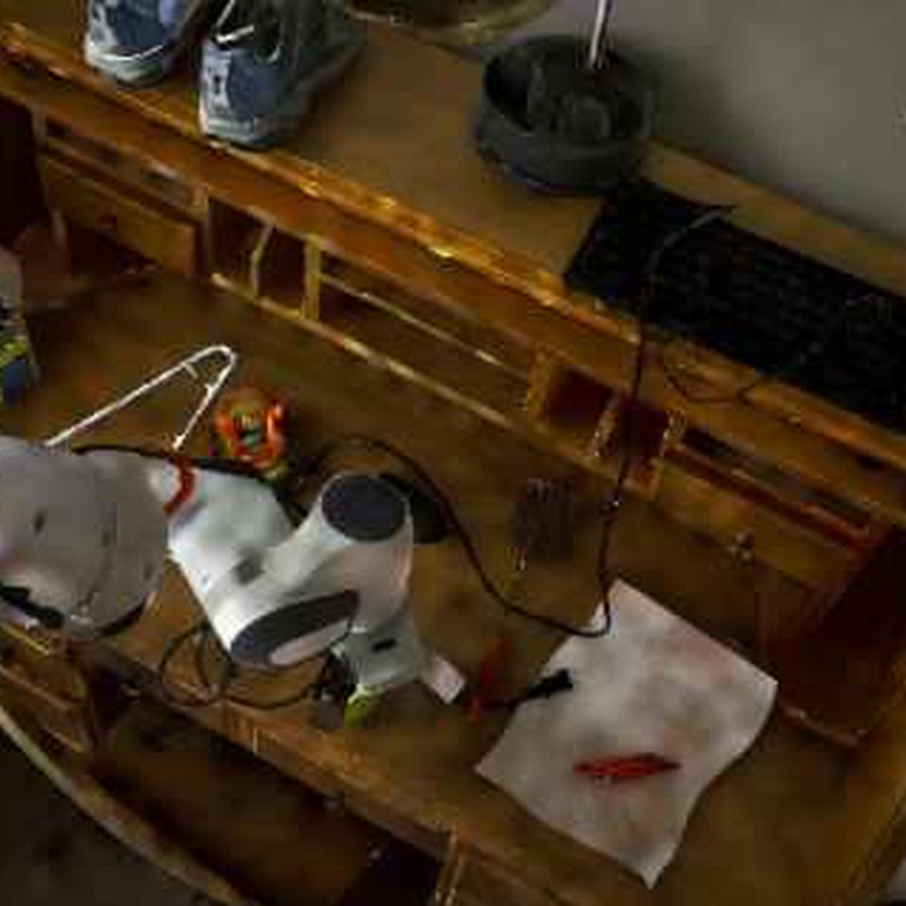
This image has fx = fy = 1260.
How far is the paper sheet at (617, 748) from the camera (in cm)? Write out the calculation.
Actual size ≈ 26.0 cm
Opposite edges: (562, 831), (698, 629)
Apparent size = sqrt((698 - 562)^2 + (831 - 629)^2) = 244 px
Depth = focal length * actual size / apparent size = 1260 * 26.0 / 244 = 134.3 cm
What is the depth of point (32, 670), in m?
1.614
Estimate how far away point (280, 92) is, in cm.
114.1
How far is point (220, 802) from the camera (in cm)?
160.1
